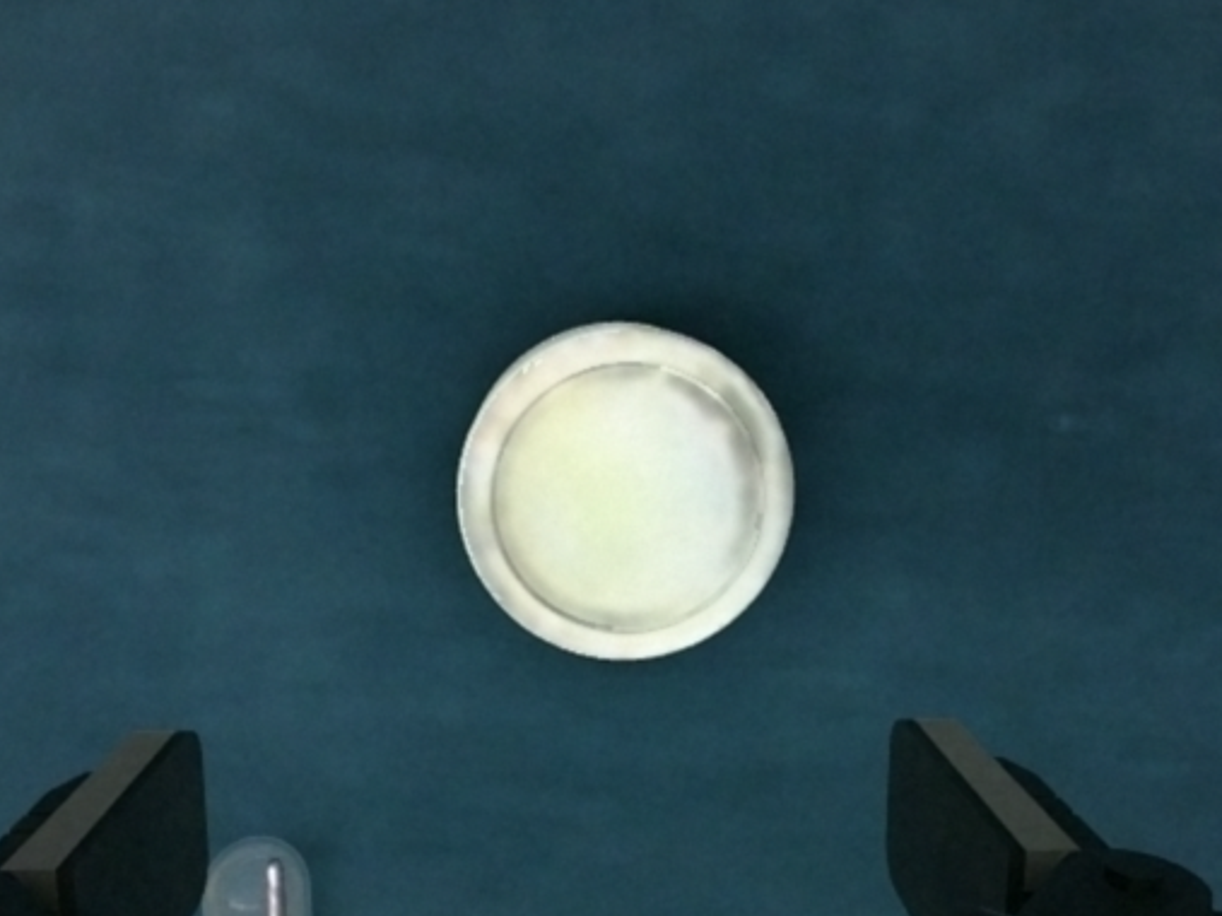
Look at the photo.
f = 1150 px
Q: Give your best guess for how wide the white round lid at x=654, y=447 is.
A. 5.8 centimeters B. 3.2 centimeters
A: A
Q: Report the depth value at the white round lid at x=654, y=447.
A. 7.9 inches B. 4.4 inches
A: A
